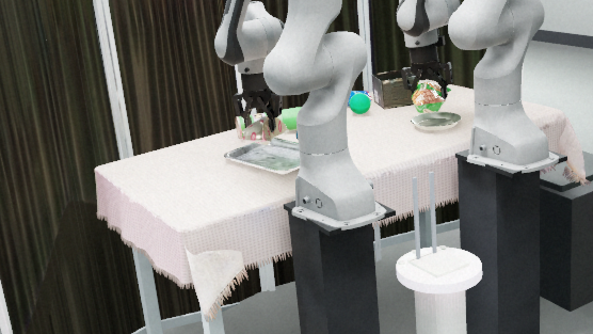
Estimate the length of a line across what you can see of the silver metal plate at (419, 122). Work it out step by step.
Real span: about 13.6 cm
Opposite edges: (410, 121), (459, 121)
Apparent span = 459 - 410 = 49 px
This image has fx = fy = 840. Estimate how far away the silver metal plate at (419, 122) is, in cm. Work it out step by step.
Distance = focal length * real span / apparent span = 840 * 13.6 / 49 = 233.1 cm
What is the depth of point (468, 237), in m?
2.192
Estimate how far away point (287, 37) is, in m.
1.755
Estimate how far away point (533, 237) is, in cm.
214.2
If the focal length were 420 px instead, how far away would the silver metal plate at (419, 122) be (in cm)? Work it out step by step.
Distance = focal length * real span / apparent span = 420 * 13.6 / 49 = 116.6 cm
